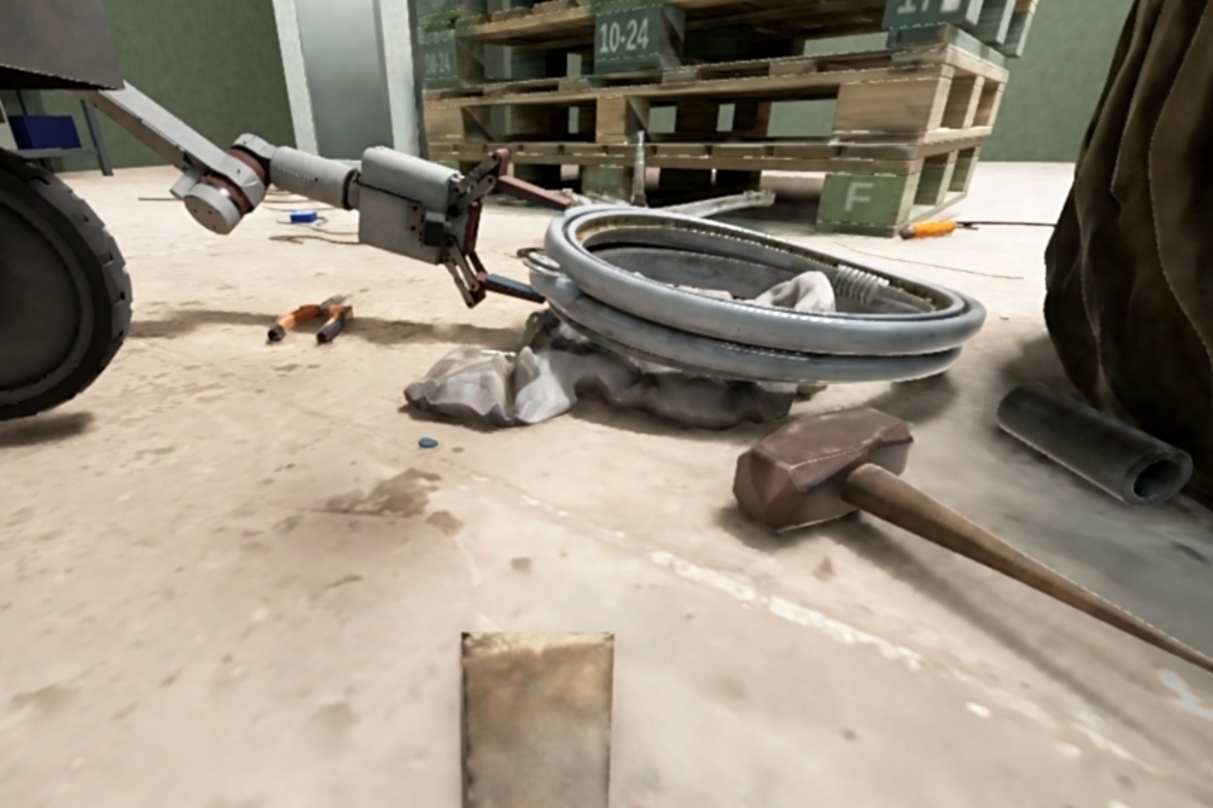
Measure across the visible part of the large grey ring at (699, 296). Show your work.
True span ≈ 30.2 cm
Opposite edges: (529, 254), (956, 361)
Apparent span = √((956 - 529)² + (361 - 254)²) = 440 px
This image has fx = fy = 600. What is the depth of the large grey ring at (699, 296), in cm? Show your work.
Depth = focal length · true span / apparent span = 600 · 30.2 / 440 = 41.2 cm
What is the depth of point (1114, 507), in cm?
31.5
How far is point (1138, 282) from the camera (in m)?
0.340
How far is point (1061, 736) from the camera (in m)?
0.198
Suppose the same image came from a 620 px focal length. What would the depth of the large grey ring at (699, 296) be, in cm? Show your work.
Depth = focal length · true span / apparent span = 620 · 30.2 / 440 = 42.6 cm
